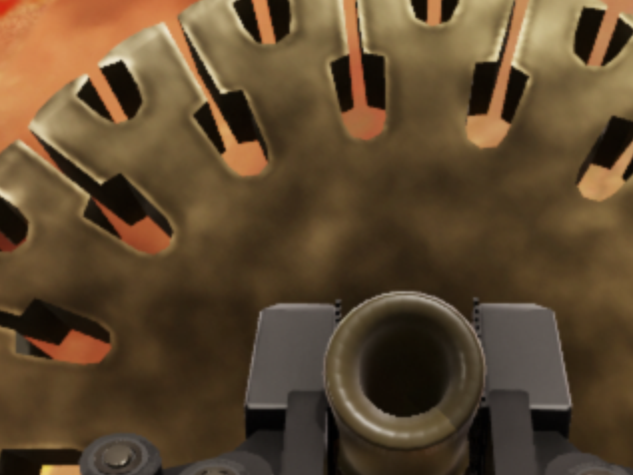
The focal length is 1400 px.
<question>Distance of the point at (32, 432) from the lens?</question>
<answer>0.180 m</answer>
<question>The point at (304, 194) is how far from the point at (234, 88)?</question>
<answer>0.018 m</answer>
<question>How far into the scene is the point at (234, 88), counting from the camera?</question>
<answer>0.191 m</answer>
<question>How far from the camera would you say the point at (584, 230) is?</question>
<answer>0.183 m</answer>
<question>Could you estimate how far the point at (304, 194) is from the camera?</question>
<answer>0.186 m</answer>
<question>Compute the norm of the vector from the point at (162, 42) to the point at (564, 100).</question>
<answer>0.055 m</answer>
